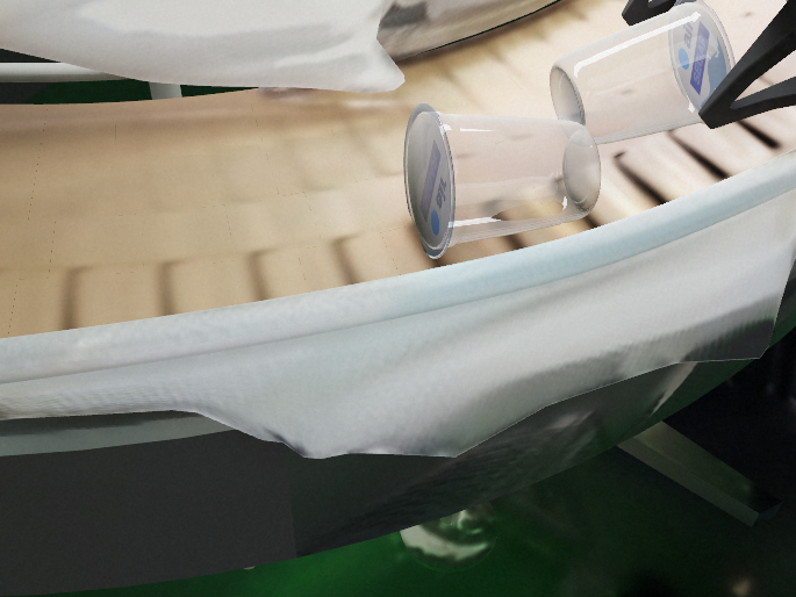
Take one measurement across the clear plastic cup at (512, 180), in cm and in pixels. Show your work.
True size ≈ 9.9 cm
Opposite edges: (404, 180), (600, 180)
Size in pixels = 600 - 404 = 196 px
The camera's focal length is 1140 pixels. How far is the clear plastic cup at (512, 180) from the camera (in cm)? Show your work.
Depth = focal length · true size / size in pixels = 1140 · 9.9 / 196 = 57.6 cm
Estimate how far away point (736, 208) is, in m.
0.536
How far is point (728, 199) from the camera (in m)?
0.532
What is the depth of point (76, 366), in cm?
44.1
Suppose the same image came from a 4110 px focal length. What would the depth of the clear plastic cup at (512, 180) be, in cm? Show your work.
Depth = focal length · true size / size in pixels = 4110 · 9.9 / 196 = 207.6 cm
